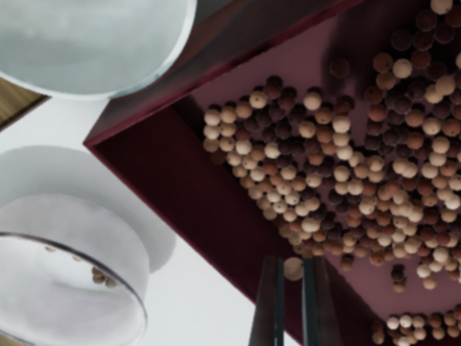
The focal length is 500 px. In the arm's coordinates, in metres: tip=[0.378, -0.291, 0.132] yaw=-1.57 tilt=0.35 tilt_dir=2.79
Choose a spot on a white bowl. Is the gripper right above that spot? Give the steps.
White bowl: pixel (2, 285)
Where the gripper would land: (313, 141)
Gap right in the image ≈ -0.188 m
Gap up in the image ≈ -0.113 m
Image right, in the arm's axes = (cos(yaw), sin(yaw)) = (cos(-1.57), sin(-1.57)) = (0.001, -1.000)
Image up, in the arm's axes = (-sin(yaw), cos(yaw)) = (1.000, 0.001)
Move = gap right · image right + gap up · image up = -0.188 · (0.001, -1.000) + (-0.113) · (1.000, 0.001) = (-0.113, 0.188) m
Goal = tip + move = (0.378, -0.291) + (-0.113, 0.188) = (0.265, -0.103) m
Length of the move = √((-0.113)² + 0.188²) = 0.219 m
Lined up (within 0.02 m)? 0.219 ≥ 0.02, so no
